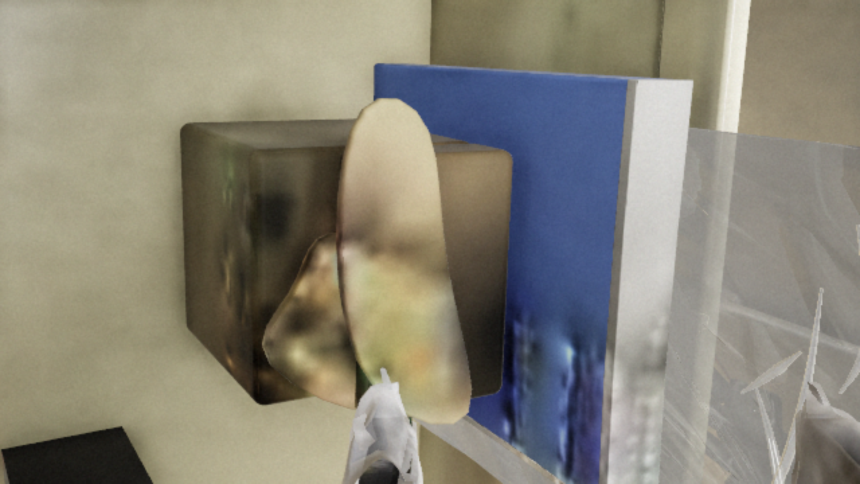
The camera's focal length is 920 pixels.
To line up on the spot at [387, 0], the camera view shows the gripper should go up.
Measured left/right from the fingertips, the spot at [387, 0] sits 1.6in left.
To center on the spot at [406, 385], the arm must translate left.
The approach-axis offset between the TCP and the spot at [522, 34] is 7.3in.
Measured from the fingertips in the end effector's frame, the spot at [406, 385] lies 1.3in left, 1.2in down and 4.2in forward.
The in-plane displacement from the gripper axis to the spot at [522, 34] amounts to 0.4in right and 3.0in up.
